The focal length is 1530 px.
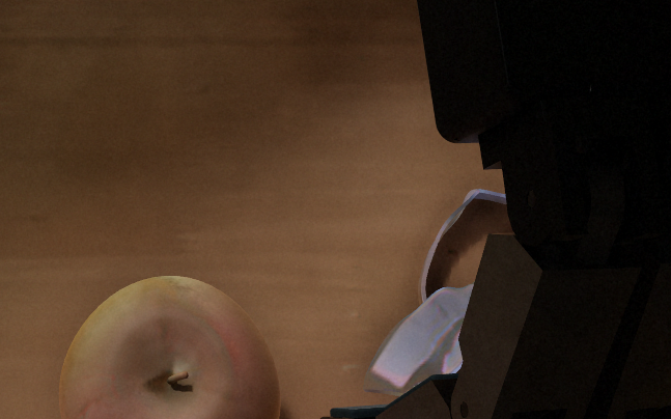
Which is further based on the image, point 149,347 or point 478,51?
point 149,347

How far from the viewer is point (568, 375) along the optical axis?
356 mm

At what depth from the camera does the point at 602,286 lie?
344 millimetres

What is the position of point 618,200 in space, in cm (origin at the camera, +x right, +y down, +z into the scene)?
(6.2, -0.2, 33.5)

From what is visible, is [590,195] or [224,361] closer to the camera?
[590,195]

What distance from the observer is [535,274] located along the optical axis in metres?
0.337

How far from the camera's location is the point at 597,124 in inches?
13.20

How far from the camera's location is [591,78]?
0.343 metres

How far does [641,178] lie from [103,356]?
0.220 m

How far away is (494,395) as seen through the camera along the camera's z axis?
13.90 inches

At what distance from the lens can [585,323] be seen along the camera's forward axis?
0.348 meters

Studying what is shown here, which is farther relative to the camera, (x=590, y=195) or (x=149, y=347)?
(x=149, y=347)

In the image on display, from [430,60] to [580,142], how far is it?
0.045 meters

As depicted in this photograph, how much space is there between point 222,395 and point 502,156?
0.177 m

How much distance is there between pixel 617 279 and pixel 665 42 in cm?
5.7

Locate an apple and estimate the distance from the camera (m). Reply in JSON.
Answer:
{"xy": [120, 391], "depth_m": 0.492}

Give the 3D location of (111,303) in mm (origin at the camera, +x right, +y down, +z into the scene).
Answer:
(-75, 31, 511)

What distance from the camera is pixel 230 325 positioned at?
505 millimetres
